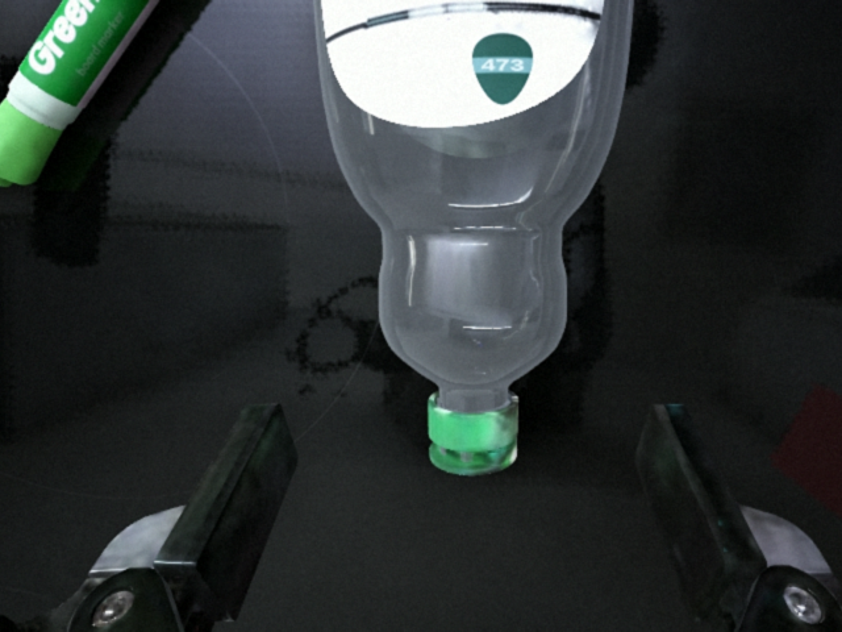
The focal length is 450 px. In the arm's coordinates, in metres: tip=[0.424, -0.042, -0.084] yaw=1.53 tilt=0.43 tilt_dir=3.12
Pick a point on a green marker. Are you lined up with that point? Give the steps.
Green marker: pixel (48, 69)
Where the gripper would land: (466, 381)
Gap right in the picture ≈ -0.132 m
Gap up in the picture ≈ 0.093 m
Picture right, in the arm's axes = (cos(yaw), sin(yaw)) = (cos(1.53), sin(1.53)) = (0.041, 0.999)
Picture up, in the arm's axes = (-sin(yaw), cos(yaw)) = (-0.999, 0.041)
Move = gap right × picture right + gap up × picture up = -0.132 × (0.041, 0.999) + 0.093 × (-0.999, 0.041) = (-0.098, -0.128) m
New position = tip + move = (0.424, -0.042) + (-0.098, -0.128) = (0.326, -0.170) m
Distance to move = √((-0.098)² + (-0.128)²) = 0.161 m
Lined up (within 0.02 m)? 0.161 ≥ 0.02, so no
